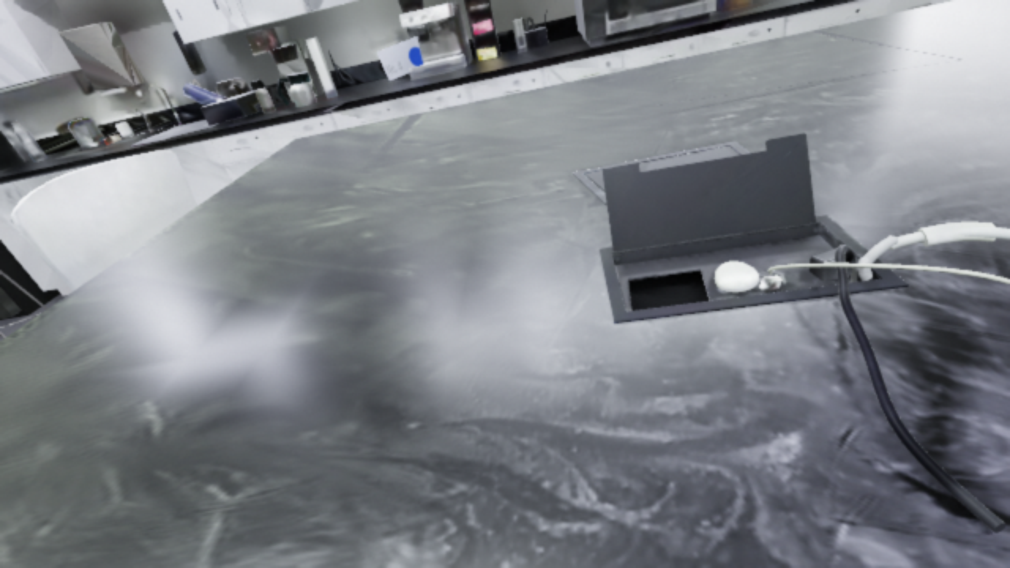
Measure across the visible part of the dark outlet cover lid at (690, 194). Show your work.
True size ≈ 19.6 cm
Endpoints: (607, 206), (810, 177)
Size in the image = sqrt((810 - 607)^2 + (206 - 177)^2) = 205 px
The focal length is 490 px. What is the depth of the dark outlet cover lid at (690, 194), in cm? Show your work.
Distance = focal length * true size / size in the image = 490 * 19.6 / 205 = 46.8 cm
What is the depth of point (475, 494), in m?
0.31
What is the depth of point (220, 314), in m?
0.58
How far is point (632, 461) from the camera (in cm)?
30.3
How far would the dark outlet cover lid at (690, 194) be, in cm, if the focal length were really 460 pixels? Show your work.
Distance = focal length * true size / size in the image = 460 * 19.6 / 205 = 44.0 cm
